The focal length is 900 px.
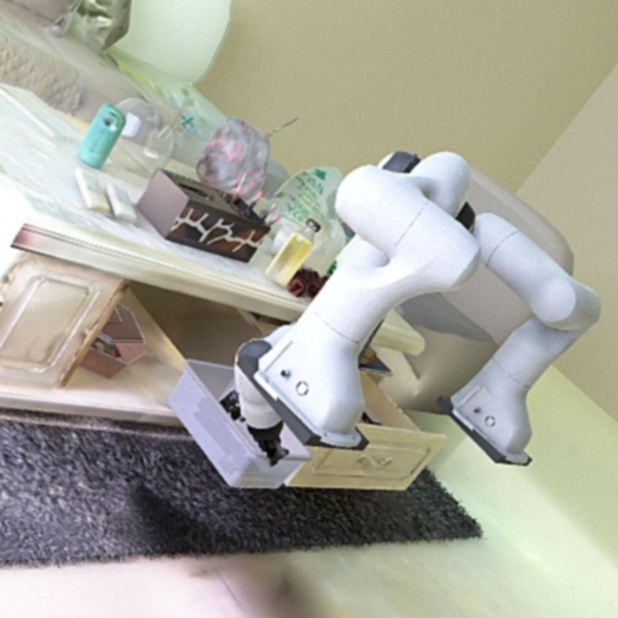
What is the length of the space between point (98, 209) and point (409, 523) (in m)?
1.328

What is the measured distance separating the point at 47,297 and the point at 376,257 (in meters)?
0.627

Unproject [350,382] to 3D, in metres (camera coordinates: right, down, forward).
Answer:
(0.068, 0.119, 1.457)

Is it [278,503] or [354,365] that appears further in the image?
[278,503]

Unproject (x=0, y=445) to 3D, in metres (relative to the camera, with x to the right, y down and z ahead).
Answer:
(-0.578, 0.256, 1.651)

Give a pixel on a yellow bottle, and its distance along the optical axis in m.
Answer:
(279,271), 2.043 m

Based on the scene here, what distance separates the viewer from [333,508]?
7.587 feet

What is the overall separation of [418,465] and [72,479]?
1058 mm

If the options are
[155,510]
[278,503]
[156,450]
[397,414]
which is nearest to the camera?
[155,510]

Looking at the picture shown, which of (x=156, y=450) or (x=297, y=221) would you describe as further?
(x=297, y=221)

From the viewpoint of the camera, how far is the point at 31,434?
1743mm

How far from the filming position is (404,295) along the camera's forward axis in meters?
1.436

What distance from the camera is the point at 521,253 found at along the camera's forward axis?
6.616 feet

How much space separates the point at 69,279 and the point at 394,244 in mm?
625

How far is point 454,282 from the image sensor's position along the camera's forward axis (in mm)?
1412

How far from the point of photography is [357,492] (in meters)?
2.472

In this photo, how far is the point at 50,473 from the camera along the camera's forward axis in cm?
167.5

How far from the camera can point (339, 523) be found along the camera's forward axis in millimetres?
2260

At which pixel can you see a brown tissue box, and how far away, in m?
[195,227], 1.866 m

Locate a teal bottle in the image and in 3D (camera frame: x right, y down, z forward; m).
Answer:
(96, 141), at (-0.453, -0.355, 1.913)
